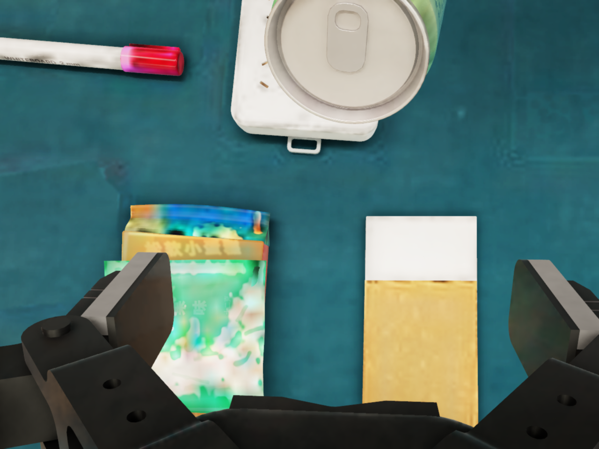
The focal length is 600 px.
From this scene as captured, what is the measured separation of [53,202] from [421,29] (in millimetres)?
299

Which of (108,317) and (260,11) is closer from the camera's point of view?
(108,317)

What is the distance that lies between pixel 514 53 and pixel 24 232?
0.340 meters

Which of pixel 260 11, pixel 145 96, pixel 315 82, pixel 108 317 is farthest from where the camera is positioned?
pixel 145 96

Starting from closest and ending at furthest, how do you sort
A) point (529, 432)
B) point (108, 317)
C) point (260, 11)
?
point (529, 432) → point (108, 317) → point (260, 11)

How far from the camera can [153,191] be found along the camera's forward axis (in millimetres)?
394

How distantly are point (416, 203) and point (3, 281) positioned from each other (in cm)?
27.4

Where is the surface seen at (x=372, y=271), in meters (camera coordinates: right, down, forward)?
(0.045, 0.029, 0.373)

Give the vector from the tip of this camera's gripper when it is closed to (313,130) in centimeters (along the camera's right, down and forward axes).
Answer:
(-0.2, -7.2, 20.7)

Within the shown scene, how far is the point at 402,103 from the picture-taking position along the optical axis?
201mm

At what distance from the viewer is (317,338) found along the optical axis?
37.6cm

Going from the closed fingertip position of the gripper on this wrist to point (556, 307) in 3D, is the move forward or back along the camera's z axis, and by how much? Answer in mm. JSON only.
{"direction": "back", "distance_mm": 39}

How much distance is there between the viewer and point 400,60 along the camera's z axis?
0.194 meters

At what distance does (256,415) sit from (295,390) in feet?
0.976

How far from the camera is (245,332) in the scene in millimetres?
350

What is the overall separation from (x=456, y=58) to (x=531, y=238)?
0.124 metres

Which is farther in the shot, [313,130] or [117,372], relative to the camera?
[313,130]

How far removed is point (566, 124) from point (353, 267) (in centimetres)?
16.1

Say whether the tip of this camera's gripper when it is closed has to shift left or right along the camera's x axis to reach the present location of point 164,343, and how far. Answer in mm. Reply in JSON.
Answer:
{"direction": "left", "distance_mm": 44}

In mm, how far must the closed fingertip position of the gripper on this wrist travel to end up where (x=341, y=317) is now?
225

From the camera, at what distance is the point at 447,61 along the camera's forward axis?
387mm

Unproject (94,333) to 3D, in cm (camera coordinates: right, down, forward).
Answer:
(-3.7, 1.9, 10.8)

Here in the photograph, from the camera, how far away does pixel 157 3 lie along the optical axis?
40.6cm

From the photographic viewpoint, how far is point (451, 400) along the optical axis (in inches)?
14.21

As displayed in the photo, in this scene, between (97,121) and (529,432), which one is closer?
(529,432)

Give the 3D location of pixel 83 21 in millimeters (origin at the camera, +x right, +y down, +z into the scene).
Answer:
(-147, -138, 409)

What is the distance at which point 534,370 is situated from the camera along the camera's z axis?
13.0cm
